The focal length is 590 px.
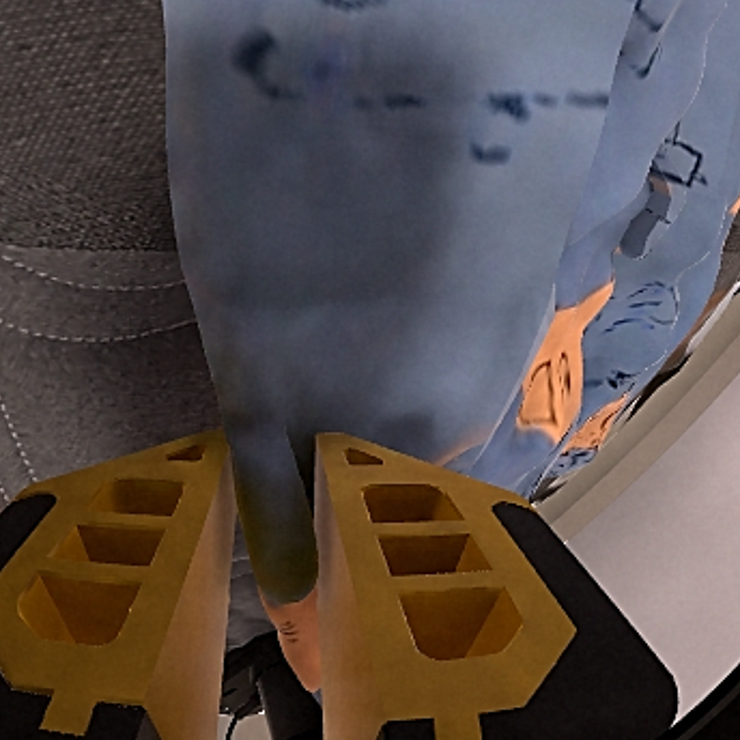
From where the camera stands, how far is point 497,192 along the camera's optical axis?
82 mm

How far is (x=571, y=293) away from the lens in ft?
0.498

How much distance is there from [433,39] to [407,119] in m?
0.011

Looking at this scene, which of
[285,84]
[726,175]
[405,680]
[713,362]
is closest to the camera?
[405,680]

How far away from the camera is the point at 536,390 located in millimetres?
168

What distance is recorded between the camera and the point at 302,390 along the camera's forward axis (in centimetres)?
8.6

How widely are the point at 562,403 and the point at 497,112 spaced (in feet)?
0.365

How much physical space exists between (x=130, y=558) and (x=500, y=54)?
0.080 metres

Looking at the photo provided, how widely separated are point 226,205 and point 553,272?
5.6 cm

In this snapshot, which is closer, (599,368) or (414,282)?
(414,282)

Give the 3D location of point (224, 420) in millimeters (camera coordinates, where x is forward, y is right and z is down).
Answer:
(84, -21, 7)

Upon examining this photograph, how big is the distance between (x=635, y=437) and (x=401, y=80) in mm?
1609

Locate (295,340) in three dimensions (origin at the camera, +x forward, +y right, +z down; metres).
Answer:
(0.080, -0.010, -0.004)

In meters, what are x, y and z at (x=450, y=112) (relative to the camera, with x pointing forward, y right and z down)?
(0.074, 0.012, -0.034)

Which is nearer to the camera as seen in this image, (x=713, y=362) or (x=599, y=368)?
(x=599, y=368)

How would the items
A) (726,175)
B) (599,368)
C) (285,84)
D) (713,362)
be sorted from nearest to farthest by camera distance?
(285,84) → (726,175) → (599,368) → (713,362)

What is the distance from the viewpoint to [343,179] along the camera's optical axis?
7.4 cm

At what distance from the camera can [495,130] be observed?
0.077m

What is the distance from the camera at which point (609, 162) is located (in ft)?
0.406

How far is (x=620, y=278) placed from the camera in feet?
0.760

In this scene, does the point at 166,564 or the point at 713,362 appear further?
the point at 713,362

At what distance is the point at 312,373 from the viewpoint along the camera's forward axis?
0.280ft

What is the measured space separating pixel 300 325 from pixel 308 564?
3.4cm
